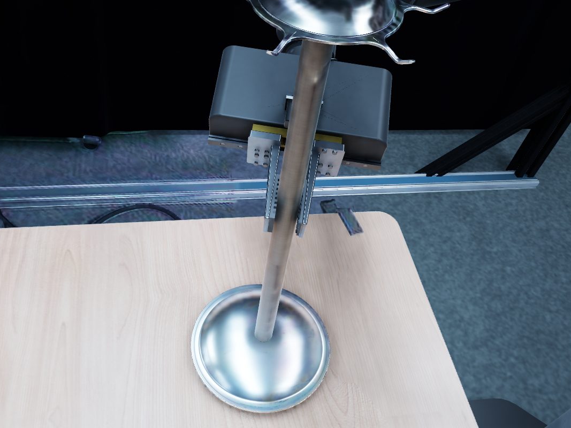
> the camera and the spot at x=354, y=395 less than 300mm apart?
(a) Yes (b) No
b
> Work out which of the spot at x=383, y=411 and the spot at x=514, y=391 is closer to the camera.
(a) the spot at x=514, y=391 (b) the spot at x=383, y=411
b
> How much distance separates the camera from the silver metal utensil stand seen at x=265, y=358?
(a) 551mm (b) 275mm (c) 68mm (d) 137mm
a
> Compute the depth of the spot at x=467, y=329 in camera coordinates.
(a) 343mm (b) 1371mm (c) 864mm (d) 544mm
b
